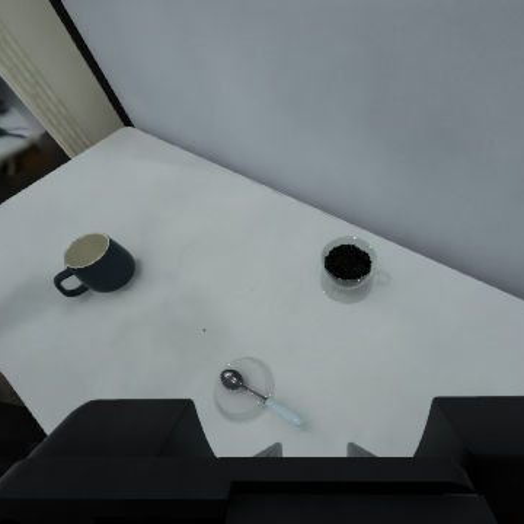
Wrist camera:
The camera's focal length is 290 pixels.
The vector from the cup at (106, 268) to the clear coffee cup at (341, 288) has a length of 41.0 centimeters.
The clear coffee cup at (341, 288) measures 10.5 centimeters across.
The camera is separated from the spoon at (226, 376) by 45.1 centimeters.
